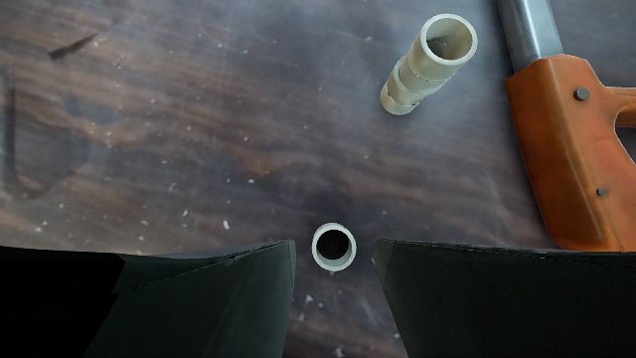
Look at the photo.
> Work out how far pixel (314, 16) is from the camera's viewpoint. Report lengths in metres. Answer in a sentence.
It's roughly 0.116 m from the lens.
> the pipe ring at (331, 263) vs pixel (349, 33), which is further away
Answer in a sentence.
Pixel (349, 33) lies farther out.
> Answer this for the image: pixel (80, 64) closer to the camera than pixel (630, 194)?
No.
> is the camera less than 0.048 m away from pixel (247, 188)
No.
> What depth would a depth sensor at the camera report for pixel (315, 53) in metres? Tell me briefly.
0.113 m from the camera.
> please estimate depth for pixel (372, 94)
Report lengths in metres. Answer in a sentence.
I'd say 0.110 m.
